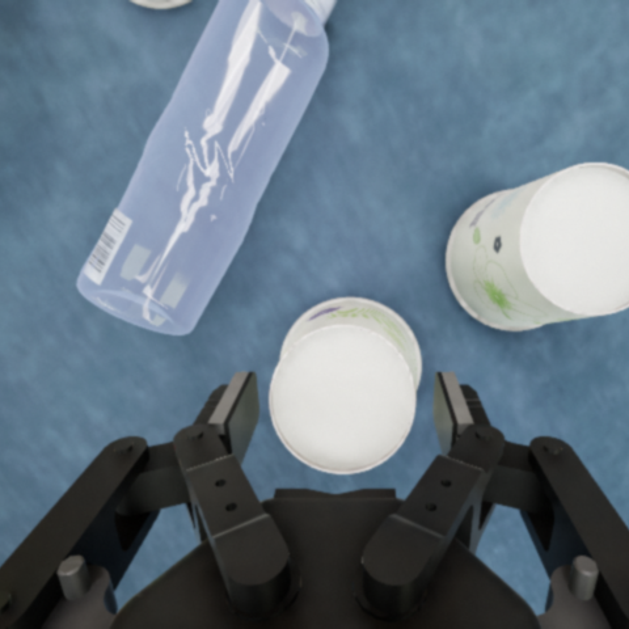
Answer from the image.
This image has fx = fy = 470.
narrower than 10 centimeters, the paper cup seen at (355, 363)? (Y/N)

Y

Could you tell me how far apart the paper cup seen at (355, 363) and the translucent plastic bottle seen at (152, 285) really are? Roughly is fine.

10 centimeters

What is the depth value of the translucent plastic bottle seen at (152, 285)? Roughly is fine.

20 centimeters

